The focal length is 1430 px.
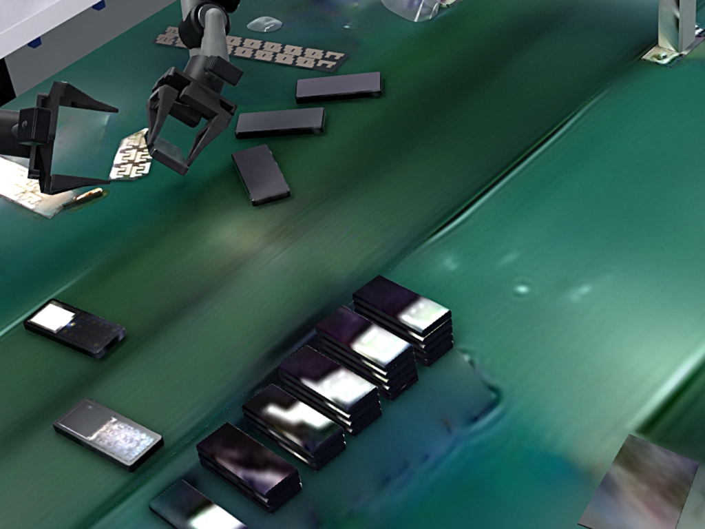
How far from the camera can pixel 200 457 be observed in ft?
4.933

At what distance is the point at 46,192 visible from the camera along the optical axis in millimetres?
1799

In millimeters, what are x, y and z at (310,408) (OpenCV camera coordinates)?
(-44, 152, 1521)

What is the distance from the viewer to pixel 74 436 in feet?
5.120

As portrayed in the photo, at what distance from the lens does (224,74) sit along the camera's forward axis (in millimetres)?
1802

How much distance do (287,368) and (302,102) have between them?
0.616 metres

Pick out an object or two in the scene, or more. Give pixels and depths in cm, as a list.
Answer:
- flat rectangular block (317, 120): 200.9 cm

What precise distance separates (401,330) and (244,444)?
0.225 m

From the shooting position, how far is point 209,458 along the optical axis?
1.488m

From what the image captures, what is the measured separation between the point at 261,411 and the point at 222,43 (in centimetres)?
58.5

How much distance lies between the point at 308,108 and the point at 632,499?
2.775 feet

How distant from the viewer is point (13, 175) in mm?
2011

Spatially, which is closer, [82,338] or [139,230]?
[82,338]

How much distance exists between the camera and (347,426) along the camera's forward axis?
4.972 ft

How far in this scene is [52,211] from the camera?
6.329 ft

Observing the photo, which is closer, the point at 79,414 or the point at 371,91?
the point at 79,414

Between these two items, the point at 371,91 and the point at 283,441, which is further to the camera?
the point at 371,91

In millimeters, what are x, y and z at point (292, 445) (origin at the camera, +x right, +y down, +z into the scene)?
(-63, 188, 1496)
